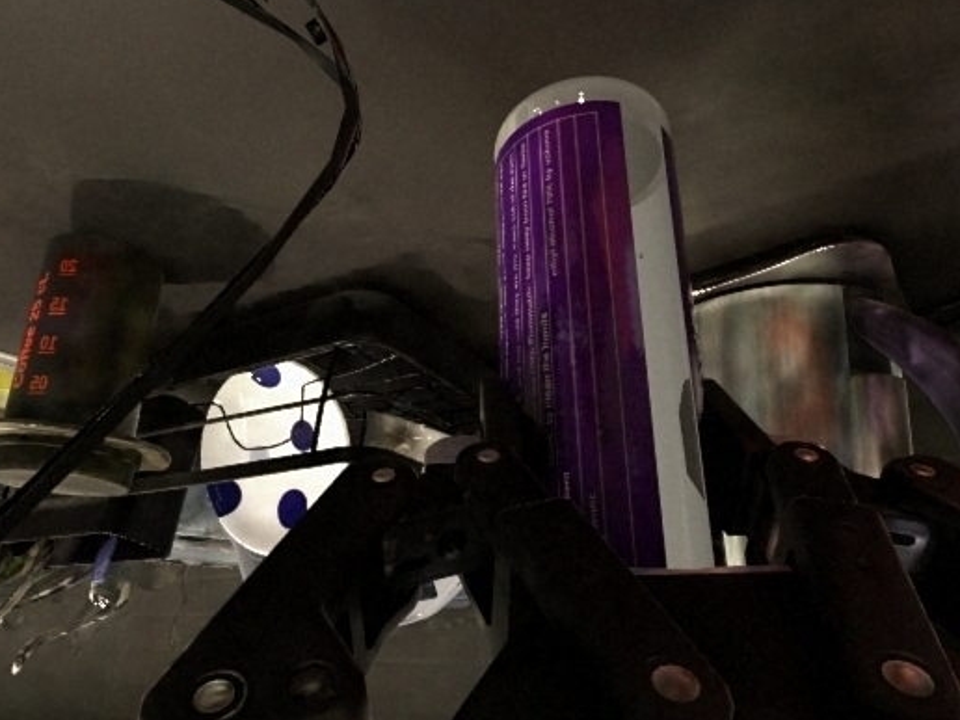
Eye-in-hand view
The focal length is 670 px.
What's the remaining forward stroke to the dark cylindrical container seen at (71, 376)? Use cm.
18.0
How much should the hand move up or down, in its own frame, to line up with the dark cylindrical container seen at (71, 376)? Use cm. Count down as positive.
6.4
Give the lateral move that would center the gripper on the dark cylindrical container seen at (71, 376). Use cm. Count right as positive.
-23.6
